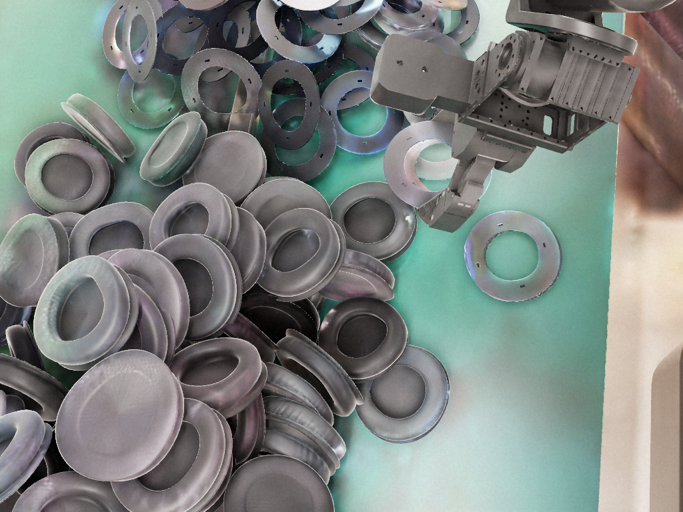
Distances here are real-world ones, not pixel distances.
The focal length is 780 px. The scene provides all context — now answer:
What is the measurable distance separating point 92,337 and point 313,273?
0.21m

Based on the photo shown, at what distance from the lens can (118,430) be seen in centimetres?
57.9

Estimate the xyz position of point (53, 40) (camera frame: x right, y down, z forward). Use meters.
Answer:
(-0.368, -0.275, 0.999)

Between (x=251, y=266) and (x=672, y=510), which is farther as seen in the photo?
(x=672, y=510)

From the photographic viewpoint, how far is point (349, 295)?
0.81 metres

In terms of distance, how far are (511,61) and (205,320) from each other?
0.34 metres

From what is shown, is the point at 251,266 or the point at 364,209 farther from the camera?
the point at 364,209

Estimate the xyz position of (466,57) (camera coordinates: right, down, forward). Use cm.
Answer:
(13.9, -22.1, 87.2)

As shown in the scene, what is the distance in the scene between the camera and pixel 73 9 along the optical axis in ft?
3.31

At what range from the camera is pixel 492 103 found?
2.065 ft

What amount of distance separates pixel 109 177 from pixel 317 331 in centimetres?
32.0

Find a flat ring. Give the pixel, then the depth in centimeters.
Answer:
[431, 129], 80.6 centimeters

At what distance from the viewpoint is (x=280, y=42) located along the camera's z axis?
0.84 metres

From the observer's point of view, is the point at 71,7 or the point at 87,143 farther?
the point at 71,7

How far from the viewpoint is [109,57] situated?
961mm

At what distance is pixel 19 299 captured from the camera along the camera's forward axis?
2.567 feet

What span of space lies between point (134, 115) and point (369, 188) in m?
0.31

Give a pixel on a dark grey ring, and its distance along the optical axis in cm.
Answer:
(303,245), 76.6 cm

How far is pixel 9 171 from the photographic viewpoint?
3.101ft
